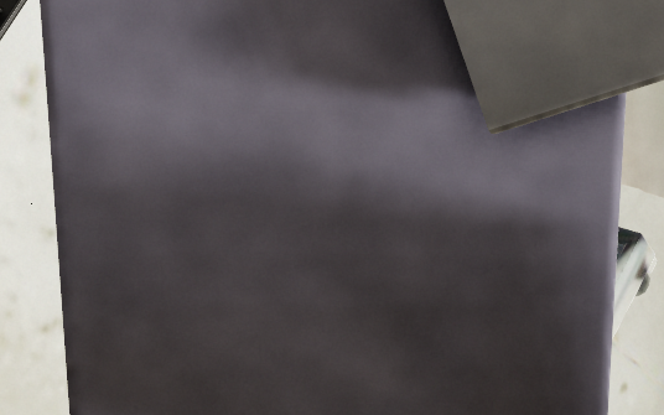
(1) What's the camera depth reading for point (533, 332)? [centimetres]
Solution: About 11.0 cm
(2) camera to point (439, 213) distance pls
[centimetres]
Solution: About 10.8 cm
(3) From this vantage point, how far off is point (416, 4)? [centimetres]
Solution: About 10.2 cm
